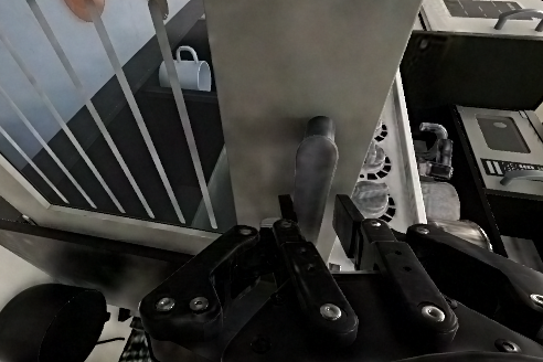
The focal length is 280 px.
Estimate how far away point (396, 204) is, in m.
0.33
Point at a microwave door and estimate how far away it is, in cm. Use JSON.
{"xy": [498, 136], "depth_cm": 61.9}
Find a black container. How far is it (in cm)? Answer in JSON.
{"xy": [62, 343], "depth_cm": 45.8}
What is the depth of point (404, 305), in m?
0.07
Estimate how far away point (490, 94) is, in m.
0.65
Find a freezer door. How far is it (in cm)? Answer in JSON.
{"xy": [496, 16], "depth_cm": 62.5}
